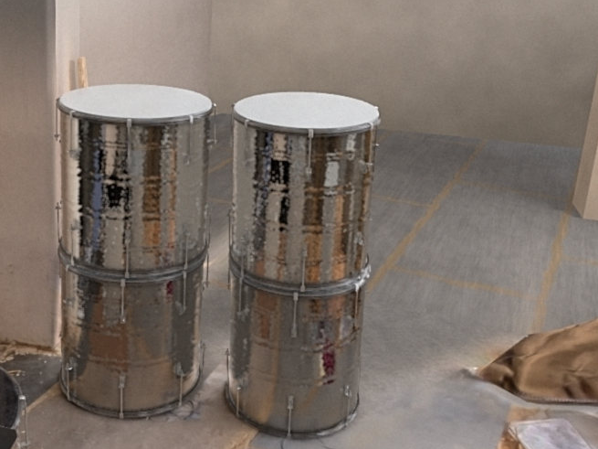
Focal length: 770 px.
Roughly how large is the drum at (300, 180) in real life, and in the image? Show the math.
Physical size ≈ 56.3 cm
Endpoints: (292, 289), (307, 92)
Size in the image = √((307 − 292)² + (289 − 92)²) = 198 px
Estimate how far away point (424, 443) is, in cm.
218.6
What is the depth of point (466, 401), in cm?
239.1
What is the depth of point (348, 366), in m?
2.184
